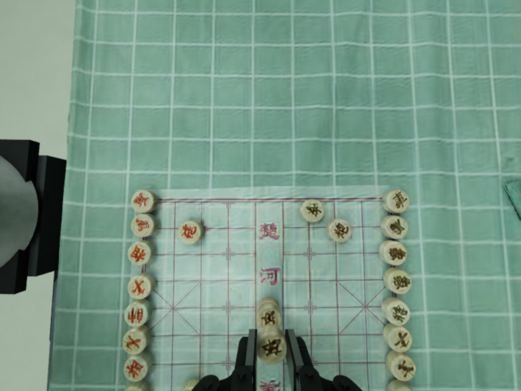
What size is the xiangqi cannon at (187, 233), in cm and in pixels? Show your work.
Real span ≈ 2.6 cm
Opposite edges: (181, 240), (199, 223)
Span in the image = sqrt((199 - 181)^2 + (240 - 223)^2) = 25 px
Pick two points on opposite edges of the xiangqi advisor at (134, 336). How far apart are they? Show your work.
Real span ≈ 2.5 cm
Opposite edges: (128, 330), (145, 347)
Span in the image = sqrt((145 - 128)^2 + (347 - 330)^2) = 24 px
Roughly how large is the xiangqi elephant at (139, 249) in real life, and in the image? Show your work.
Real span ≈ 2.4 cm
Opposite edges: (136, 242), (146, 262)
Span in the image = sqrt((146 - 136)^2 + (262 - 242)^2) = 22 px
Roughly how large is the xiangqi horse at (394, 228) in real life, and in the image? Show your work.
Real span ≈ 2.4 cm
Opposite edges: (394, 215), (394, 238)
Span in the image = 238 - 215 = 23 px
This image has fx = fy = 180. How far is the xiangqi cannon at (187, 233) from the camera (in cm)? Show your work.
Distance = focal length * real span / span in the image = 180 * 2.6 / 25 = 18.7 cm
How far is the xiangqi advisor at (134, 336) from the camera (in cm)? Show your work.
Distance = focal length * real span / span in the image = 180 * 2.5 / 24 = 18.8 cm
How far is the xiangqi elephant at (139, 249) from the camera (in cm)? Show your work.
Distance = focal length * real span / span in the image = 180 * 2.4 / 22 = 19.6 cm
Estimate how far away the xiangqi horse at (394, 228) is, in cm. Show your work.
Distance = focal length * real span / span in the image = 180 * 2.4 / 23 = 18.8 cm
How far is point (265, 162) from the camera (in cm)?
21.0
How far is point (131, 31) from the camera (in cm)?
22.1
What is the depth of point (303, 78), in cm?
21.6
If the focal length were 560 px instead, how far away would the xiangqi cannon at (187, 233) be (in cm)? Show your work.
Distance = focal length * real span / span in the image = 560 * 2.6 / 25 = 58.2 cm
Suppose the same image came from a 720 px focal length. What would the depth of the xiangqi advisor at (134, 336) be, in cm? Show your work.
Distance = focal length * real span / span in the image = 720 * 2.5 / 24 = 75.0 cm
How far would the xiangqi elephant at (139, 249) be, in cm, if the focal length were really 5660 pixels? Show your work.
Distance = focal length * real span / span in the image = 5660 * 2.4 / 22 = 617.5 cm
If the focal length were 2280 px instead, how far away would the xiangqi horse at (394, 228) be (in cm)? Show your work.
Distance = focal length * real span / span in the image = 2280 * 2.4 / 23 = 237.9 cm
